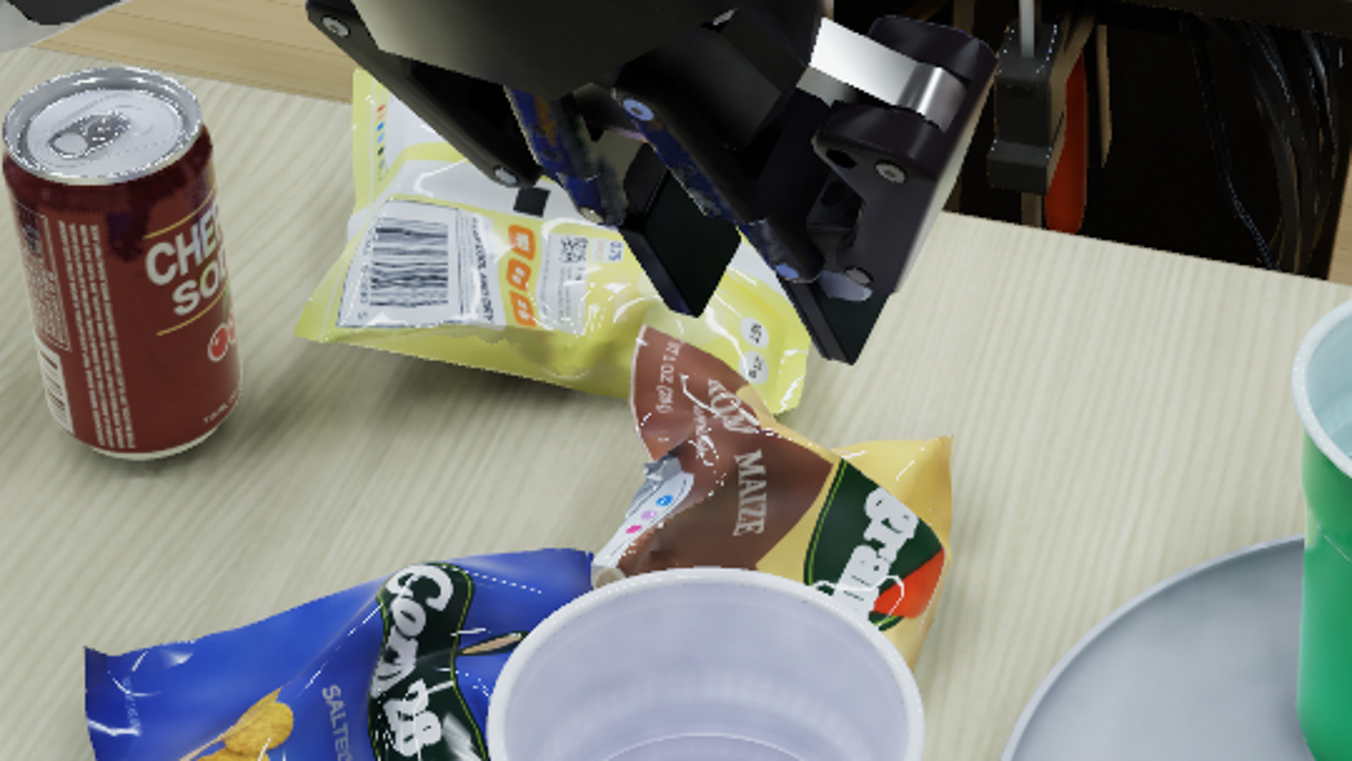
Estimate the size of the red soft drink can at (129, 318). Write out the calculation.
Real size ≈ 11.3 cm
Edge pixels: (94, 67), (150, 458)
Size in pixels = sqrt((150 - 94)^2 + (458 - 67)^2) = 395 px
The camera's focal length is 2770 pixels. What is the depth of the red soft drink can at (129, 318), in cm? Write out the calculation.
Depth = focal length * real size / size in pixels = 2770 * 11.3 / 395 = 79.2 cm
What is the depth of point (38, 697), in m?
0.74
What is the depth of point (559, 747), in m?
0.62
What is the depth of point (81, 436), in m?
0.81
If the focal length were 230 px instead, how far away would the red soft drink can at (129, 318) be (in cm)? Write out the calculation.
Depth = focal length * real size / size in pixels = 230 * 11.3 / 395 = 6.6 cm
